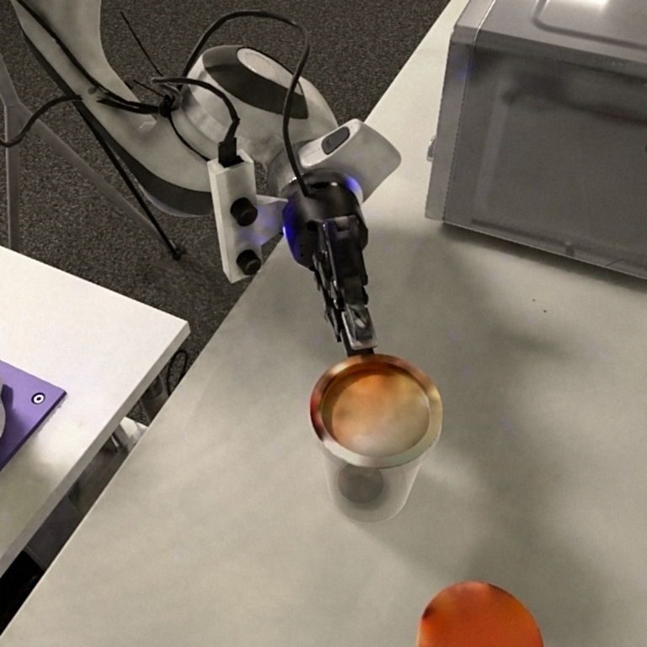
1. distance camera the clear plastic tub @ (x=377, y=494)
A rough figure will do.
54 centimeters
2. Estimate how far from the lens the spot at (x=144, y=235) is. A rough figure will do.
212 centimeters
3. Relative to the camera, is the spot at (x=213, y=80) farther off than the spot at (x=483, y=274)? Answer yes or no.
no
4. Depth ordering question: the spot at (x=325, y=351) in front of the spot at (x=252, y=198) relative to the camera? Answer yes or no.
no
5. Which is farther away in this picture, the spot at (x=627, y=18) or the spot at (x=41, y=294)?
the spot at (x=41, y=294)
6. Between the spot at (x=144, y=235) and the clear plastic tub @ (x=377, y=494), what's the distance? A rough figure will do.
173 centimeters
